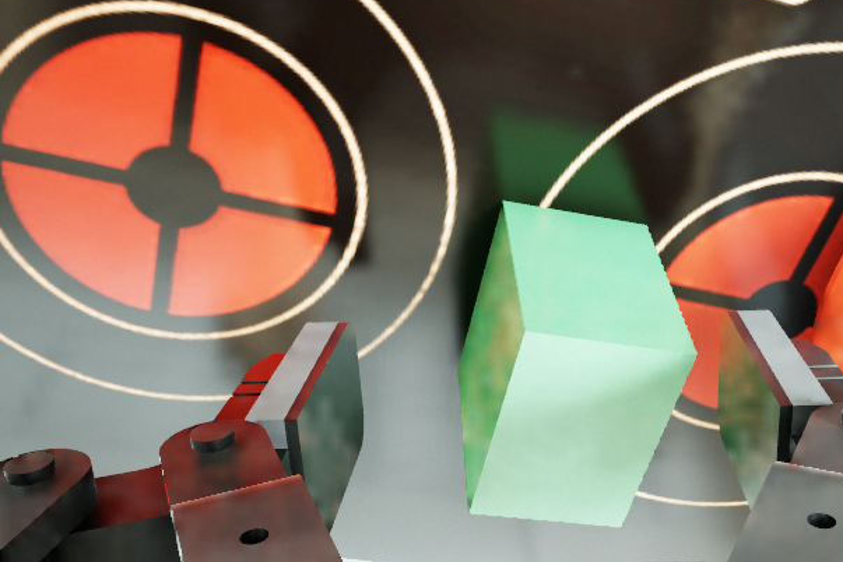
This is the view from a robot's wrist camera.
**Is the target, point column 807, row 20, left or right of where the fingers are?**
Right

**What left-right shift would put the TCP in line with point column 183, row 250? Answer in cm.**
Left 6.1 cm

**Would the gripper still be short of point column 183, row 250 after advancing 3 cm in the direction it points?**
No

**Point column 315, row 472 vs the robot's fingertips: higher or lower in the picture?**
Lower

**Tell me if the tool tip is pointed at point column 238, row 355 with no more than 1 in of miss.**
No

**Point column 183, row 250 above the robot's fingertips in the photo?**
Yes

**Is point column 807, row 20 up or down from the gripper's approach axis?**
Up

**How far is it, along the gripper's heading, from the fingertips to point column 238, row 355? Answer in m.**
About 0.023 m

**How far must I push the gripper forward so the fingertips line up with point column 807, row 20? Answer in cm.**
About 1.8 cm

